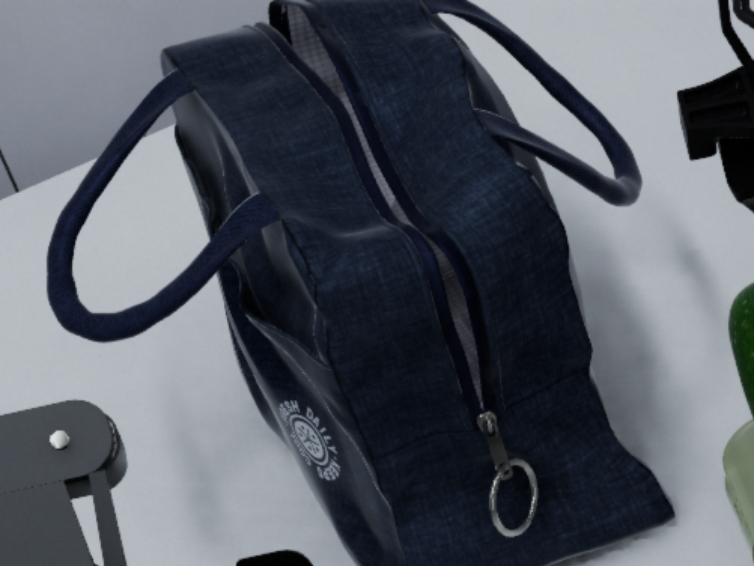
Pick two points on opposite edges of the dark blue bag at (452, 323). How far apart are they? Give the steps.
Actual size ≈ 28.4 cm
Endpoints: (161, 67), (672, 517)
Size in pixels = sqrt((672 - 161)^2 + (517 - 67)^2) = 681 px
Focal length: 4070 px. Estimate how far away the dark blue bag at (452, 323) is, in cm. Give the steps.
Depth = focal length * actual size / size in pixels = 4070 * 28.4 / 681 = 169.7 cm
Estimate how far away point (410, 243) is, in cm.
158.4
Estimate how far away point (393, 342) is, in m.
1.59
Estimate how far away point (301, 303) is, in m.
1.62
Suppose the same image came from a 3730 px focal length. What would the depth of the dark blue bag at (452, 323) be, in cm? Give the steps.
Depth = focal length * actual size / size in pixels = 3730 * 28.4 / 681 = 155.6 cm
